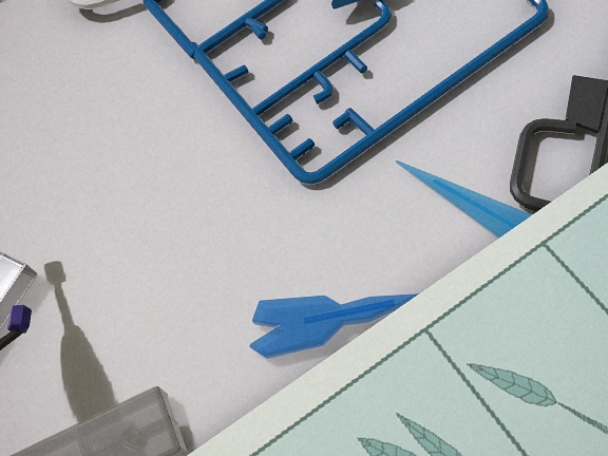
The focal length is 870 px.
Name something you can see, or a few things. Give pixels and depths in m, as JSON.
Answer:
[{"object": "blue runner", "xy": [207, 46], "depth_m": 0.251}, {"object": "dark grey runner", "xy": [601, 108], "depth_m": 0.218}]

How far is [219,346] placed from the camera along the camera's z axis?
0.697 ft

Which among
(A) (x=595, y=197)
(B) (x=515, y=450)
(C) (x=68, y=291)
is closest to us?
(B) (x=515, y=450)

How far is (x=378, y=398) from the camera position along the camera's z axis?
0.632 ft

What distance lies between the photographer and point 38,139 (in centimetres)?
25.2

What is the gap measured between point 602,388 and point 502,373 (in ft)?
0.069

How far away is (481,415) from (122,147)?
0.124 m

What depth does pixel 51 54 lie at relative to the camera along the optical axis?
0.871 feet

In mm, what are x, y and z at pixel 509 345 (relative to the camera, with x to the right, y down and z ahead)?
(46, 26, 192)

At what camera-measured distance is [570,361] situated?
18.8 centimetres

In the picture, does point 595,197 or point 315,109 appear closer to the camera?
point 595,197

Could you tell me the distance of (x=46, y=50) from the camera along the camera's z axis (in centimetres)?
26.7

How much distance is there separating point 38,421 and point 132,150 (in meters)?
0.077

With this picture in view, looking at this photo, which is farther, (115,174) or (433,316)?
(115,174)

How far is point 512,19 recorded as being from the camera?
0.784ft

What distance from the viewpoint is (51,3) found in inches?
10.82

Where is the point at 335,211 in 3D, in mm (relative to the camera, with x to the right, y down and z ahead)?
(8, -4, 223)

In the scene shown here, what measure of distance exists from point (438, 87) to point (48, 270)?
114 millimetres
